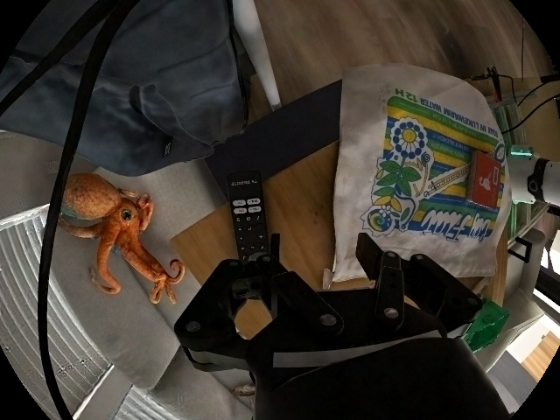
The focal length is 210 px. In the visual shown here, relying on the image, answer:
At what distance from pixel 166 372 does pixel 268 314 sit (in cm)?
103.7

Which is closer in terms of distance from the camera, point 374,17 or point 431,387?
point 431,387

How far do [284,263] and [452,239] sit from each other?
0.24m

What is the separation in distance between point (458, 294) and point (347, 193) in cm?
16.4

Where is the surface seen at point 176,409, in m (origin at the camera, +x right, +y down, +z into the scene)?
(-0.549, 1.059, 0.682)

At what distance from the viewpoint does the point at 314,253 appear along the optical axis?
0.25 m

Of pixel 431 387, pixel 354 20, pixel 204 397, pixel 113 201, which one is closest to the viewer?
pixel 431 387

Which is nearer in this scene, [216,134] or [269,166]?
[216,134]

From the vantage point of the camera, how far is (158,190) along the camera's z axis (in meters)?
0.77

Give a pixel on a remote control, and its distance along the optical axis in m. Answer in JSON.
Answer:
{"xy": [245, 187], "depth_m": 0.222}

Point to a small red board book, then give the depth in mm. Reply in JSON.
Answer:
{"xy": [489, 169], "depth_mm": 196}

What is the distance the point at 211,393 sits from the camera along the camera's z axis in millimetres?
912

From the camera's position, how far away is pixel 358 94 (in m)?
0.22

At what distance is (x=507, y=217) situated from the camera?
22.4 cm

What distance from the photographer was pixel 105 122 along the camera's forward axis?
0.19 metres

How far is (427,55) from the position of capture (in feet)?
3.08

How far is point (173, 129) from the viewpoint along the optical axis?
0.31 meters

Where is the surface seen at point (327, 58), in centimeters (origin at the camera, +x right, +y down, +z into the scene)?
(27.5, -87.6, 100.0)

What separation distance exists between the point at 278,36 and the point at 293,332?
1399 mm
